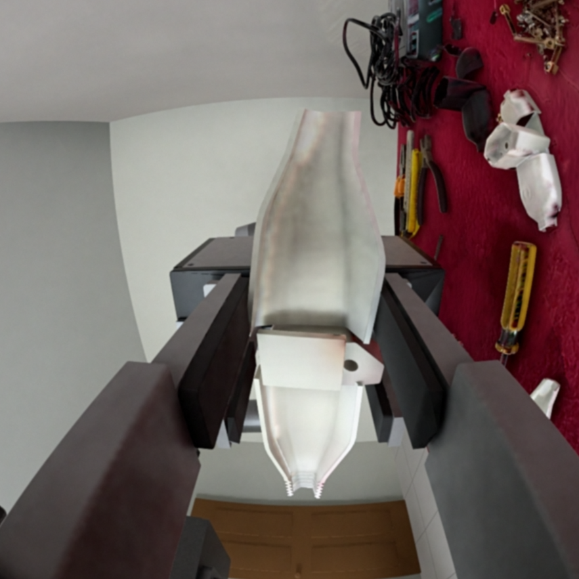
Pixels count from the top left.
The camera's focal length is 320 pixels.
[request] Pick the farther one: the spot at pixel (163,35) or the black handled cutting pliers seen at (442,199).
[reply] spot at pixel (163,35)
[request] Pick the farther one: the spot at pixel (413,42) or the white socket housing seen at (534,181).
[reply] spot at pixel (413,42)
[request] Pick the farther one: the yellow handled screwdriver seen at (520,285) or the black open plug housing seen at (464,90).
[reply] black open plug housing
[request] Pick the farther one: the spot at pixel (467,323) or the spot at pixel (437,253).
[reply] spot at pixel (437,253)
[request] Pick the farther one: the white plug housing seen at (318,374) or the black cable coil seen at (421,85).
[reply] black cable coil
